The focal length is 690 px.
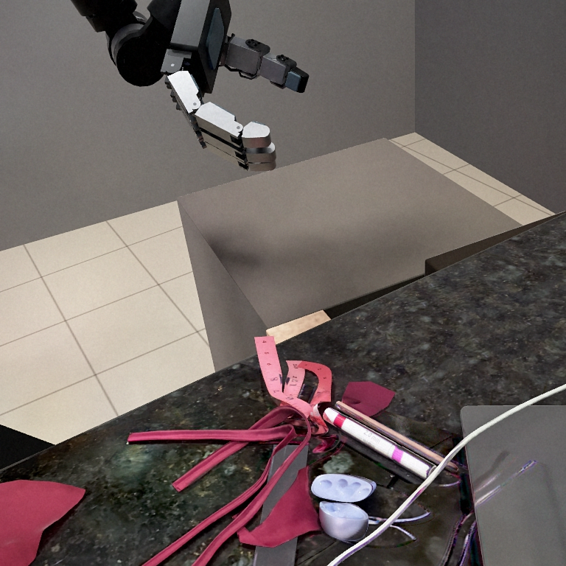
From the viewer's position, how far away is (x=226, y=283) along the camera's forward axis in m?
1.225

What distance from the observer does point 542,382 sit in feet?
2.653

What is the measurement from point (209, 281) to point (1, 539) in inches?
29.13

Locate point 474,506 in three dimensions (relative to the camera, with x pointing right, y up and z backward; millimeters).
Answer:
(186, -217, -672)

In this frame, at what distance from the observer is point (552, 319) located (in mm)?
899

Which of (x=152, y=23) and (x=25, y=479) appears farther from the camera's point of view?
(x=152, y=23)

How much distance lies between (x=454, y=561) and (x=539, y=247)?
55.6 centimetres

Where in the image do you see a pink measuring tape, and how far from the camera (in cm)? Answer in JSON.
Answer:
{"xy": [324, 389], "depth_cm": 82.4}

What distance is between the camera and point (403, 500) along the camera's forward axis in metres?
0.694

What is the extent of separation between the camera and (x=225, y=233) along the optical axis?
1.291 metres

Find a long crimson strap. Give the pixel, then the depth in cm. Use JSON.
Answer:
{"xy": [219, 539], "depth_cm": 67.3}

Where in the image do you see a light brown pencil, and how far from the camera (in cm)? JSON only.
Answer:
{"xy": [374, 424], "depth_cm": 77.0}

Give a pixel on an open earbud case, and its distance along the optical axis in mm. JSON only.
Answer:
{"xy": [334, 524], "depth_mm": 670}

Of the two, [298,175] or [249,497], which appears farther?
[298,175]

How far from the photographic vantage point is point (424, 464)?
70.6 centimetres

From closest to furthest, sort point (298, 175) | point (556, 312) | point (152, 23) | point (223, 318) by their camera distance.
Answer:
point (556, 312) → point (152, 23) → point (223, 318) → point (298, 175)

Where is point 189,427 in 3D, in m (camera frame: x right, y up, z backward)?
(-0.110, -0.169, -0.811)

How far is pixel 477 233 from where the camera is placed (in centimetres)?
119.4

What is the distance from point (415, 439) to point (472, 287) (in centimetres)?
30.0

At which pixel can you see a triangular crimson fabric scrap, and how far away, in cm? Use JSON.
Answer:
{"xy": [278, 528], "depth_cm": 67.7}

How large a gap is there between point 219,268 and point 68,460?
1.713ft

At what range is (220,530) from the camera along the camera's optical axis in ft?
2.262
